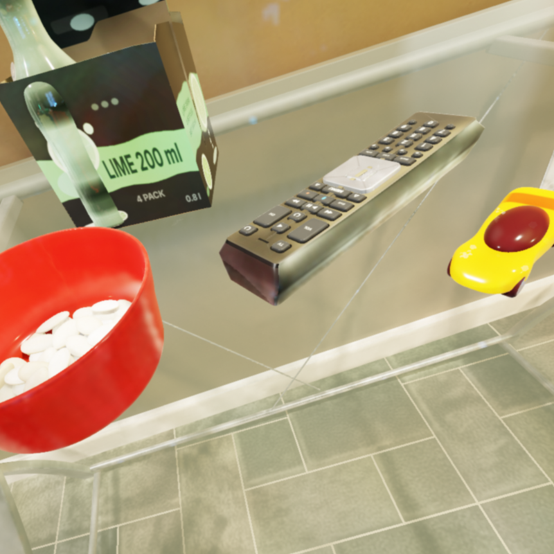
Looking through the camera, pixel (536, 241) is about 185 millimeters away.
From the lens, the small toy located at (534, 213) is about 192 millimeters away.
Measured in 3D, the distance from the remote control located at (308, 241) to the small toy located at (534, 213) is 102 millimeters.
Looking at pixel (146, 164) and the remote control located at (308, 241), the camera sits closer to the remote control located at (308, 241).
